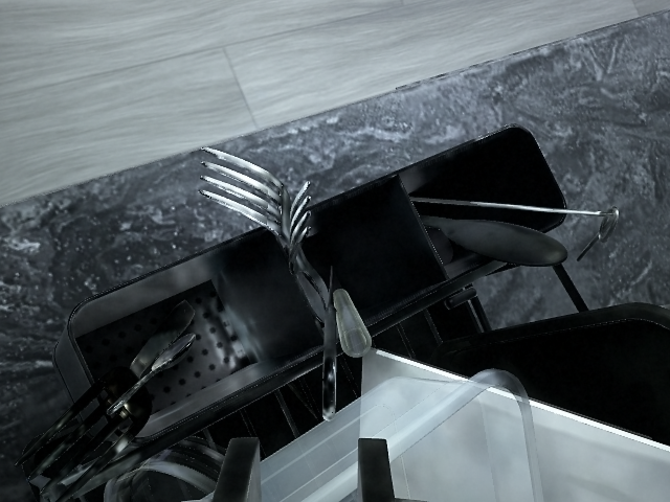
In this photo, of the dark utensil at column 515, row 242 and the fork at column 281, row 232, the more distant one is the dark utensil.
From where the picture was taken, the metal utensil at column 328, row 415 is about 23 cm away.
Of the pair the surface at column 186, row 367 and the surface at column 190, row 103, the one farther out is the surface at column 190, row 103.
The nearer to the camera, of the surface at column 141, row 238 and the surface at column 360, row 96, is the surface at column 141, row 238.
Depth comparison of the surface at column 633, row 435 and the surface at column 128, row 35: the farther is the surface at column 128, row 35.
